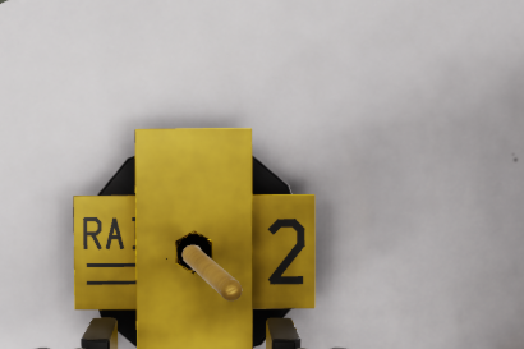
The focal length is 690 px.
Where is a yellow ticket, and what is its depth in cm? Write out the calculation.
Pixel: (201, 191)
Edges: (135, 252), (252, 251)
Size in pixels = √((252 - 135)² + (252 - 251)²) = 117 px
Actual size ≈ 3.6 cm
Distance = focal length × actual size / size in pixels = 690 × 3.6 / 117 = 21.2 cm
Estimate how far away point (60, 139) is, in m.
0.231
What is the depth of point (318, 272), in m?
0.232
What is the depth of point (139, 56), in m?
0.230
